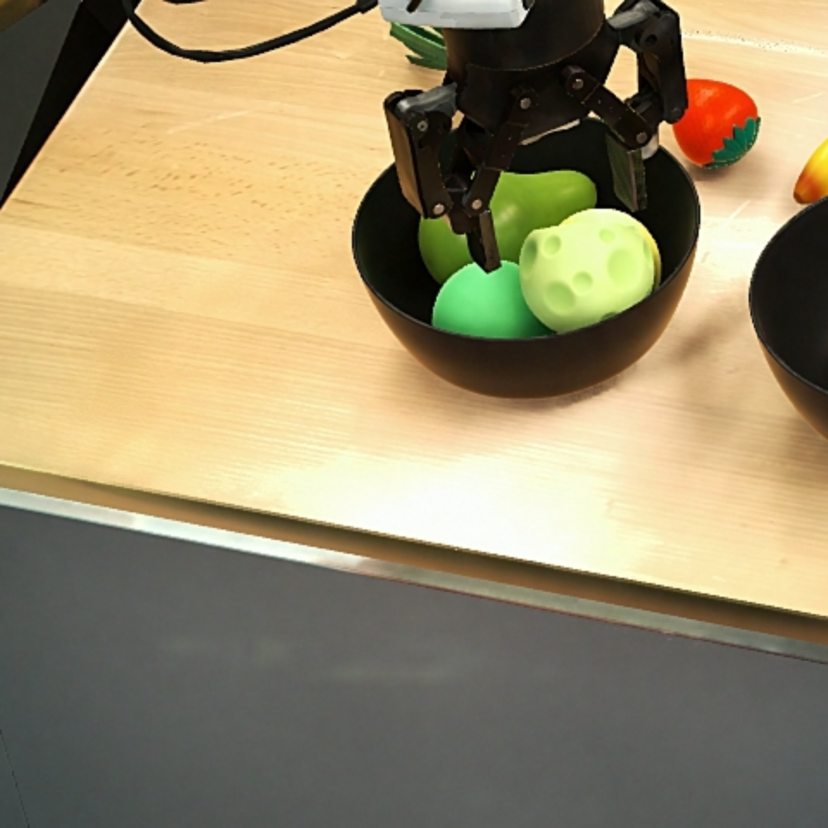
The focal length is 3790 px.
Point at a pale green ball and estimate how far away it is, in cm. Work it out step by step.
Location: (614, 261)
Edge pixels: (520, 286), (653, 260)
Size in the image = √((653 − 520)² + (286 − 260)²) = 136 px
Actual size ≈ 6.5 cm
Distance from the camera = focal length × actual size ÷ size in the image = 3790 × 6.5 ÷ 136 = 181.1 cm
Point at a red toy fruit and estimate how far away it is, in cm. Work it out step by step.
Location: (716, 104)
Edge pixels: (702, 166), (730, 84)
Size in the image = √((730 − 702)² + (166 − 84)²) = 87 px
Actual size ≈ 4.4 cm
Distance from the camera = focal length × actual size ÷ size in the image = 3790 × 4.4 ÷ 87 = 191.7 cm
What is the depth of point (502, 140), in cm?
173.5
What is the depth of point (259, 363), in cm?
189.0
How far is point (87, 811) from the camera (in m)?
2.03
